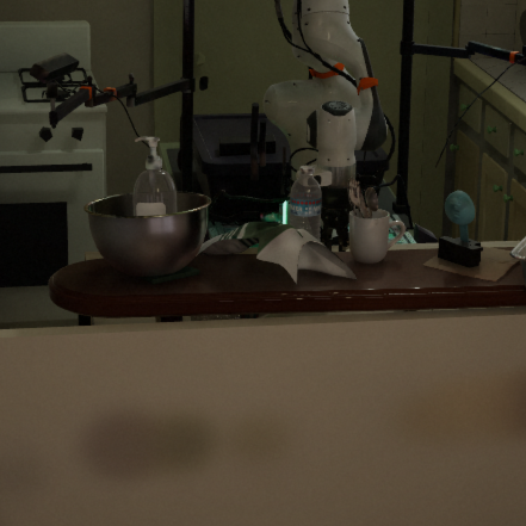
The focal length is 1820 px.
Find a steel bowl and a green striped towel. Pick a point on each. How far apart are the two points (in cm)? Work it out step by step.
Steel bowl: at (123, 234), depth ~ 354.8 cm
Green striped towel: at (309, 249), depth ~ 368.0 cm
Gap in the image plane ~ 36.4 cm
Depth gap = 368.0 - 354.8 = 13.2 cm
Distance = sqrt(gap in the image plane**2 + depth gap**2) = sqrt(36.4**2 + 13.2**2) = 38.7 cm
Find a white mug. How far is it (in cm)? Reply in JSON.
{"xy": [371, 243], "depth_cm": 372.7}
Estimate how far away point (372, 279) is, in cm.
366.1
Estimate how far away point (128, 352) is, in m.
3.515
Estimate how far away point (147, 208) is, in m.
3.592
